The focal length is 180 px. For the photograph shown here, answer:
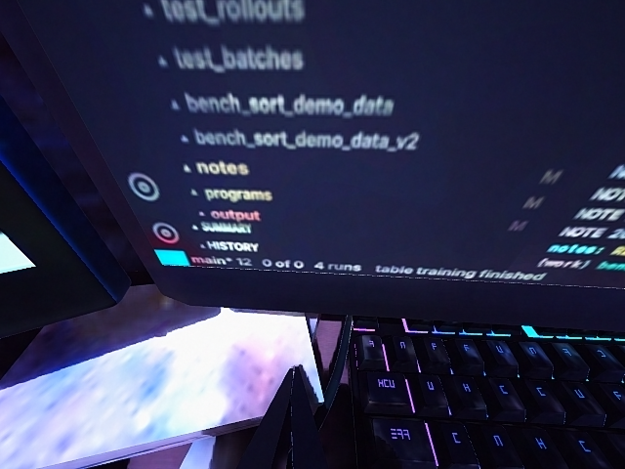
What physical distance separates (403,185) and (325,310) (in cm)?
5.0

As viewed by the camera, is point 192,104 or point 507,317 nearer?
point 192,104

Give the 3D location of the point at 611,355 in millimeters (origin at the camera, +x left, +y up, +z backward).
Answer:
(-175, -71, -108)

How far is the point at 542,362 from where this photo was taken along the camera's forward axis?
0.106 meters

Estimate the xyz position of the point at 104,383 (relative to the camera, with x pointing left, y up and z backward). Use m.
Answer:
(0.093, -0.066, -0.082)

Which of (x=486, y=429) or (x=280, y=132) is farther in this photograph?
(x=486, y=429)

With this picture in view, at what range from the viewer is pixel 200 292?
67mm

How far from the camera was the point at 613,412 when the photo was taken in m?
0.094

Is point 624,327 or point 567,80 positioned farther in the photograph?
point 624,327

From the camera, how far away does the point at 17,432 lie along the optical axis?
0.070m

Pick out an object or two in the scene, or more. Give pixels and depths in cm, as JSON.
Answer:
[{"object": "keyboard cable", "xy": [340, 364], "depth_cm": 10.5}]

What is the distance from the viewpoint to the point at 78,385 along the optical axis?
8.1 centimetres

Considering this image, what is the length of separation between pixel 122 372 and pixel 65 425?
0.019 meters

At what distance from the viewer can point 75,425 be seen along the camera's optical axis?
7.2 cm

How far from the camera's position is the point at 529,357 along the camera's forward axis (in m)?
0.108

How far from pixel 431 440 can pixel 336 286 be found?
4.35 inches

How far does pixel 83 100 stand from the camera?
0.120ft

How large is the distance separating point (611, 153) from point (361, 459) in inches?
5.79
